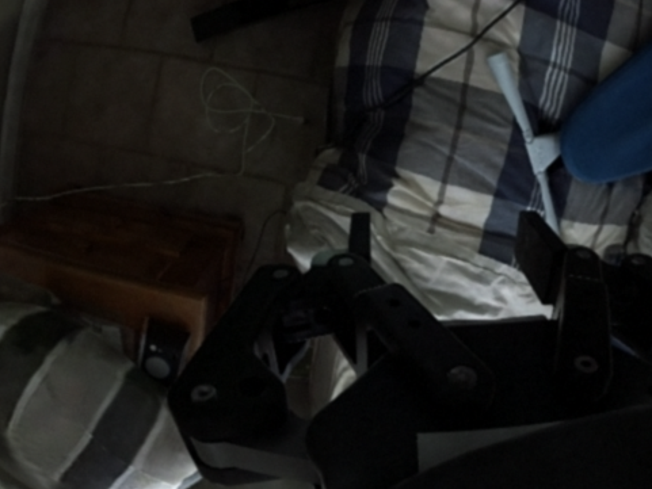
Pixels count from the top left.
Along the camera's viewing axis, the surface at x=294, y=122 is one hundred twenty centimetres out.
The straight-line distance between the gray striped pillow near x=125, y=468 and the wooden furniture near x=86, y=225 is sixty-seven centimetres.
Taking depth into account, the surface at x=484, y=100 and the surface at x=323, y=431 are fifty-nine centimetres apart.
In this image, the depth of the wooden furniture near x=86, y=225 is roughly ninety-eight centimetres.
